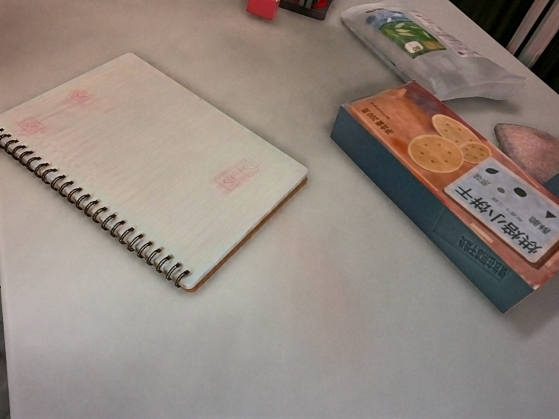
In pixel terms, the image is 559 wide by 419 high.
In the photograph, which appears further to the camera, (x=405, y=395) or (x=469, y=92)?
(x=469, y=92)

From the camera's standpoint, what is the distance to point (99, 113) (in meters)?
0.356

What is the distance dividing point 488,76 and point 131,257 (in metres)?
0.407

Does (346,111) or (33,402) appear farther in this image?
(346,111)

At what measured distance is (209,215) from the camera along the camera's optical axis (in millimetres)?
312

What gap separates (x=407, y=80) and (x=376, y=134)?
0.157 meters

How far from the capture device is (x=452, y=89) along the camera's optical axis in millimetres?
451

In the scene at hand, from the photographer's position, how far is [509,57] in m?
0.566

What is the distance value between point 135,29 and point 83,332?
1.084 ft

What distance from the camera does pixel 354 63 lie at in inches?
19.30

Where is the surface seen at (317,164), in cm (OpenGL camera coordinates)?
(3.3, 4.0, -37.9)

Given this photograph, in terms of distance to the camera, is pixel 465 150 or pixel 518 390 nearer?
pixel 518 390

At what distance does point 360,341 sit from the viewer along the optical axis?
0.928 feet

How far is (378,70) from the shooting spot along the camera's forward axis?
19.31 inches

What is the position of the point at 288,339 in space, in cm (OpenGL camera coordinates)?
(0.6, -8.2, -27.5)

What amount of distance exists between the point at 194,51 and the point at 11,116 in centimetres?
18.8

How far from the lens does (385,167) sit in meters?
0.357
